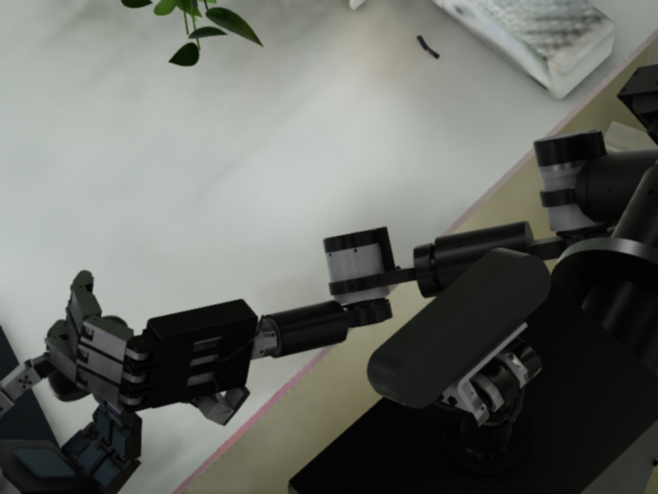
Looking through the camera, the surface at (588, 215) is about 2.03 m away.
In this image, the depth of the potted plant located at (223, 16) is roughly 2.34 m.
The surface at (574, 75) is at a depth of 2.45 m.
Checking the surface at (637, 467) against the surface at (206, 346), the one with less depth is the surface at (637, 467).
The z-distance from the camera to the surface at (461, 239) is 2.11 m.
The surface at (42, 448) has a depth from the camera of 2.12 m.
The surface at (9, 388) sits 2.08 m from the camera.
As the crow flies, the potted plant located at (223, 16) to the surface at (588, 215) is 0.58 m.
